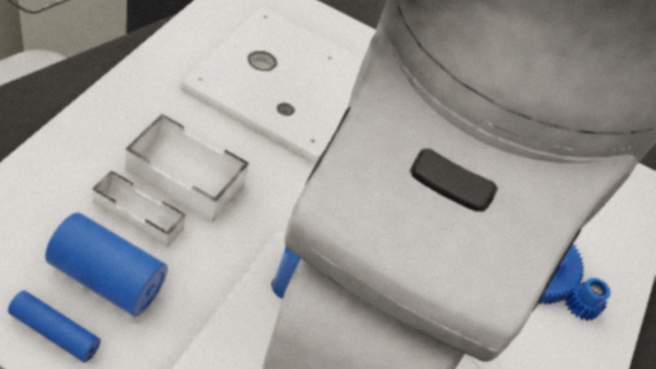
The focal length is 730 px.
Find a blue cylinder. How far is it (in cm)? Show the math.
Location: (80, 338)
Edge pixels: (12, 299), (95, 352)
Apparent span = sqrt((95 - 12)**2 + (352 - 299)**2) = 98 px
True span ~ 5.2 cm
Depth = focal length * true span / apparent span = 730 * 5.2 / 98 = 38.7 cm
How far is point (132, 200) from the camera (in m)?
0.446
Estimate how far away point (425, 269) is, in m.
0.178
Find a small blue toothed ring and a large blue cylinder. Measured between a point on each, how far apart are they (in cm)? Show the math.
Small blue toothed ring: at (584, 298), depth ~ 44.4 cm
Large blue cylinder: at (87, 249), depth ~ 38.6 cm
Gap across the image ~ 28.8 cm
Depth gap = 44.4 - 38.6 = 5.8 cm
Distance = sqrt(gap across the image**2 + depth gap**2) = sqrt(28.8**2 + 5.8**2) = 29.4 cm
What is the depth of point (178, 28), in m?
0.551
